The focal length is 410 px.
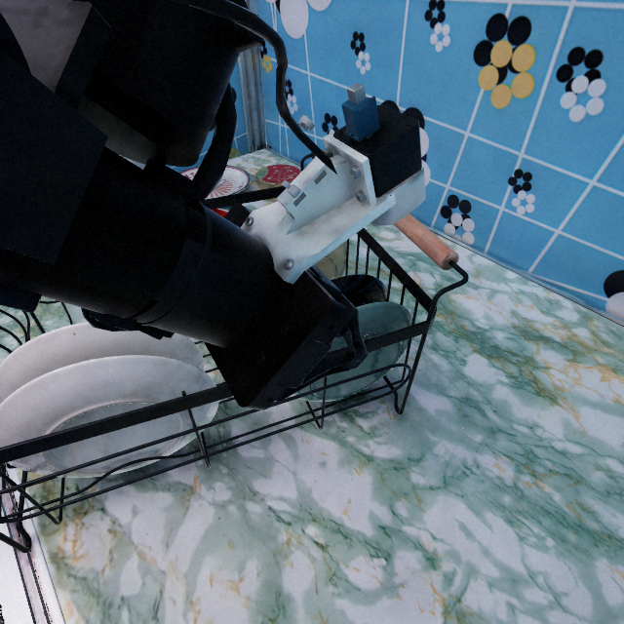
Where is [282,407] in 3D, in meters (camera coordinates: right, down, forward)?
(-0.035, 0.111, 0.481)

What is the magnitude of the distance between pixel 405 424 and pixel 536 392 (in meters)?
0.17

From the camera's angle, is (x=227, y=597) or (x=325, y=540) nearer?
(x=227, y=597)

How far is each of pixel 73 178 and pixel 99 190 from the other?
0.094ft

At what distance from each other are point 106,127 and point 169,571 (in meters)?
0.36

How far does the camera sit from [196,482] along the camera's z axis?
0.42 metres

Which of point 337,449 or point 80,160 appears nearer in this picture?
point 80,160

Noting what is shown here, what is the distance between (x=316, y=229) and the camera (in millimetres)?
195

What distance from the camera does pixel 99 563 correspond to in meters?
0.36

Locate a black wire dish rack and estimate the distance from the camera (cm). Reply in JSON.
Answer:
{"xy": [32, 447], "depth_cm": 27.7}

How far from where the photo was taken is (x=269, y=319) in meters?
0.19

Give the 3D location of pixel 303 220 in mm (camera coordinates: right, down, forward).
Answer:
(-4, -44, 196)

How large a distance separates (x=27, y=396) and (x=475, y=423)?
1.401 feet

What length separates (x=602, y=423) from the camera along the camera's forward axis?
0.46 meters

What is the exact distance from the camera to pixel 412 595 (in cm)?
34.2

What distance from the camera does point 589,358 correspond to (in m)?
0.53

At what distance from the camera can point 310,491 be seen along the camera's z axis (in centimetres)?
40.7

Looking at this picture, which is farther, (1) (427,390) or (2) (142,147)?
(1) (427,390)
